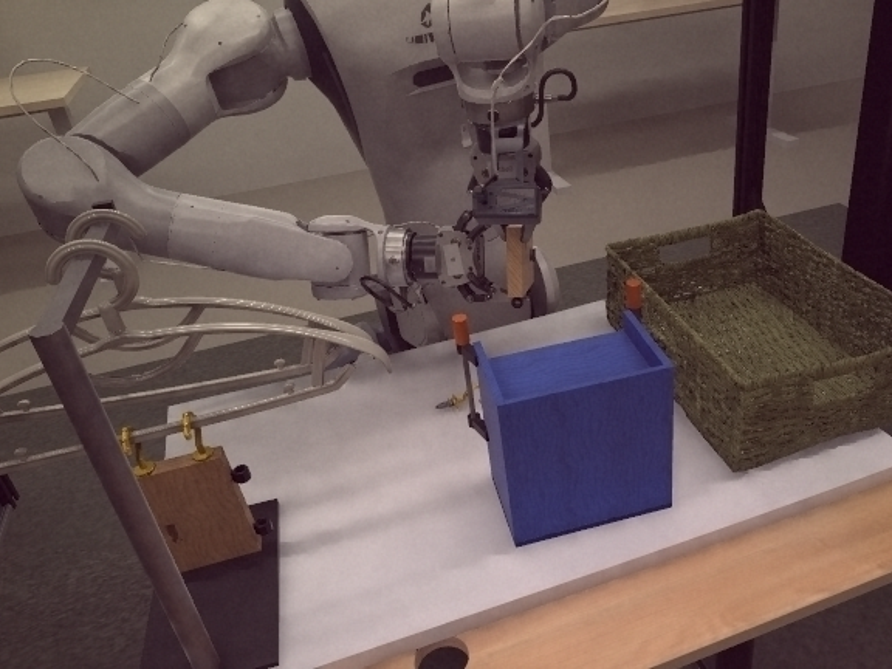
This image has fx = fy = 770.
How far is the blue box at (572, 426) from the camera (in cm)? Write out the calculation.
Actual size ≈ 19.2 cm
Edges: (487, 445), (673, 405)
Size in pixels = √((673 - 487)² + (445 - 405)²) = 190 px
Depth = focal length × actual size / size in pixels = 770 × 19.2 / 190 = 77.8 cm
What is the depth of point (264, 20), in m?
1.02
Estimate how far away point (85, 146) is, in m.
0.89
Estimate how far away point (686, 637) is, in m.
0.70
